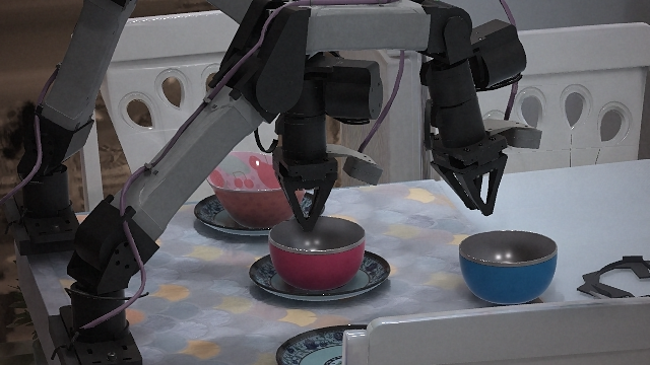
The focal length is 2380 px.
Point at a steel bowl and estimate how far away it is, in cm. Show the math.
Position in the image: (321, 252)
Endpoints: (270, 253), (363, 253)
Span in pixels = 363 − 270 = 93 px
Physical span ≈ 11.7 cm
Depth = focal length × physical span / span in pixels = 2380 × 11.7 / 93 = 299.4 cm
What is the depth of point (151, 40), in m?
3.703
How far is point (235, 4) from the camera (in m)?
2.984
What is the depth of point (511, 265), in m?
2.906
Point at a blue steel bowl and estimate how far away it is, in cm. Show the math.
Position in the image: (515, 259)
Endpoints: (460, 267), (556, 267)
Span in pixels = 556 − 460 = 96 px
Physical span ≈ 11.8 cm
Depth = focal length × physical span / span in pixels = 2380 × 11.8 / 96 = 292.5 cm
